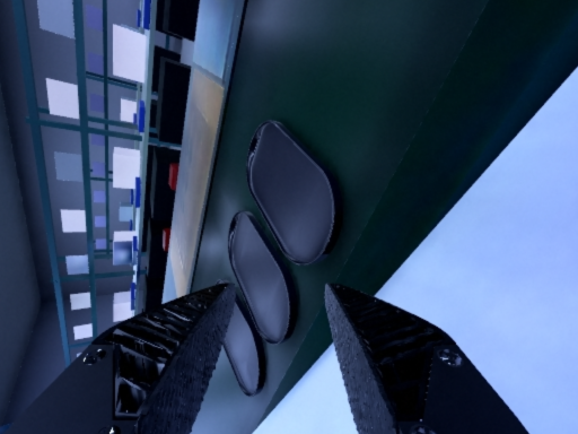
please estimate depth for pixel (248,246)
=> About 31.9 cm
I'm wondering how far pixel (248,246) is from pixel (263,263).
=> About 4.4 cm
What's the distance from my viewpoint to pixel (530,311)?
=> About 9.8 cm
Which lies at the greater depth: pixel (263,263) or pixel (519,322)?
=> Pixel (263,263)
What depth does the camera see pixel (559,229) at?
=> About 9.1 cm
Estimate the distance between the camera and pixel (334,303).
=> About 9.6 cm
